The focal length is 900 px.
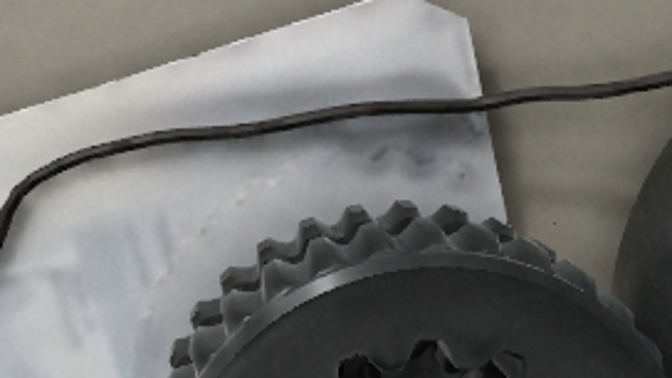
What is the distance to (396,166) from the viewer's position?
0.19 meters

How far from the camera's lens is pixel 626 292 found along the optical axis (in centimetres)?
19.6

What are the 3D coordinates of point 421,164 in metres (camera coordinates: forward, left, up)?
(0.187, -0.016, 0.005)

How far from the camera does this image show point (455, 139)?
0.613 feet

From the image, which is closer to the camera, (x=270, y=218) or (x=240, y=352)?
(x=240, y=352)

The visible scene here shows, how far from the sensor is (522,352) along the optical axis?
0.518ft

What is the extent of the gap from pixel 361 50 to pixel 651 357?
0.07 metres

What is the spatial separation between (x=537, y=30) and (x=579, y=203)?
37 mm

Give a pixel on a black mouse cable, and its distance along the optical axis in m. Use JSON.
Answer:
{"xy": [537, 95], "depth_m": 0.180}

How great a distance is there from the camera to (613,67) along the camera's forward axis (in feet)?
0.64

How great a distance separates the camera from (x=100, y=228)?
0.18m

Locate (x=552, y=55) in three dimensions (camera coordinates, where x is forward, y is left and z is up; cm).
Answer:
(19.4, -4.2, 2.6)

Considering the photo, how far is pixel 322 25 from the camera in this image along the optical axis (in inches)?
6.99

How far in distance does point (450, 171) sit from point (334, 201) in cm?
2.4

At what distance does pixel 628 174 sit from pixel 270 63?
7.9 centimetres

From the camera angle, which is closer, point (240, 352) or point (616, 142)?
point (240, 352)

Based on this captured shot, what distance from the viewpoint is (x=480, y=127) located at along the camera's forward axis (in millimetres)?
187
